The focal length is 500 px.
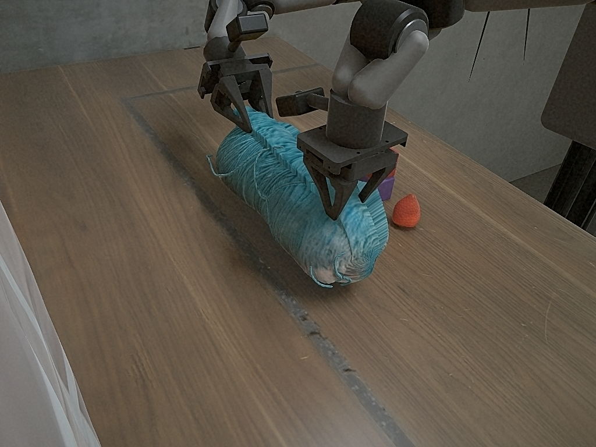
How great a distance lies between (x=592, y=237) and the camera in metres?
0.74

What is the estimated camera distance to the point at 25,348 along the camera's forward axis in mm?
68

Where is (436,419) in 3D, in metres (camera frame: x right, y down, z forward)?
(0.137, 0.195, 0.491)

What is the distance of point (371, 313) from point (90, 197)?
44.8 cm

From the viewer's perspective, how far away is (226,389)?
50.3 centimetres

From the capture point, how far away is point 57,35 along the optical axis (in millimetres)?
1080

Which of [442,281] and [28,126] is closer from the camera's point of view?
[442,281]

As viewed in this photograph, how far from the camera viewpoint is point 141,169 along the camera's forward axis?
2.636 ft

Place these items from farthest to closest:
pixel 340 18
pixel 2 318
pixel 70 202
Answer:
pixel 340 18 > pixel 70 202 > pixel 2 318

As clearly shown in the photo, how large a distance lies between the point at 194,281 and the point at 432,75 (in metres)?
1.42

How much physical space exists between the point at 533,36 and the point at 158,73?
1523 mm

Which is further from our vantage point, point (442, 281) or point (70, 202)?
point (70, 202)

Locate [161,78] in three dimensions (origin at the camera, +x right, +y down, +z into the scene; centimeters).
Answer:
(-29.9, -31.7, 108.5)

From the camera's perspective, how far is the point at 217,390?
0.50 meters

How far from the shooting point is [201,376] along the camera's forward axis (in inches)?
20.19

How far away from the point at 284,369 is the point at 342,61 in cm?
31.8

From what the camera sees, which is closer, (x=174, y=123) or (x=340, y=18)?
(x=174, y=123)

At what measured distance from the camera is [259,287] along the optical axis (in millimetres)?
616

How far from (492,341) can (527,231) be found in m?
0.24

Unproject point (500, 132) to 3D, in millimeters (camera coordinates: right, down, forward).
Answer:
(891, -400, 2176)

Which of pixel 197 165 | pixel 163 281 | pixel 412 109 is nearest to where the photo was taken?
pixel 163 281

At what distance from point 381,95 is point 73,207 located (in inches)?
19.31

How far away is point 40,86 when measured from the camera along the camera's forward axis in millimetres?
1018
